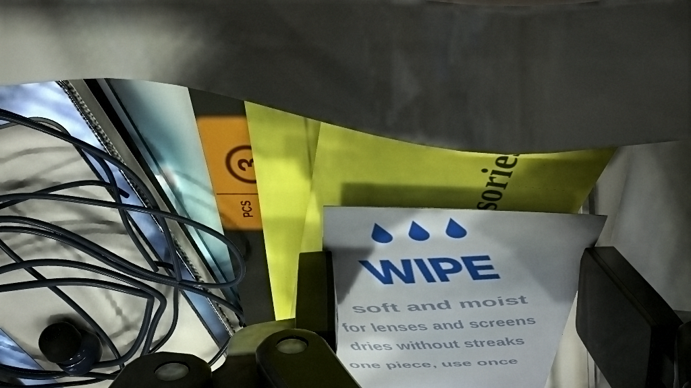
Is the earphones at (74,355) still farther away than 2 centimetres along the line the tool tip is pointing? (Y/N)
Y
Find the gripper-frame vertical offset from the pointing axis to the earphones at (74,355). (in centimeters) Roughly is fine. Spell it out.
four centimetres down
I need to center on the earphones at (74,355). Shift left or right?
left
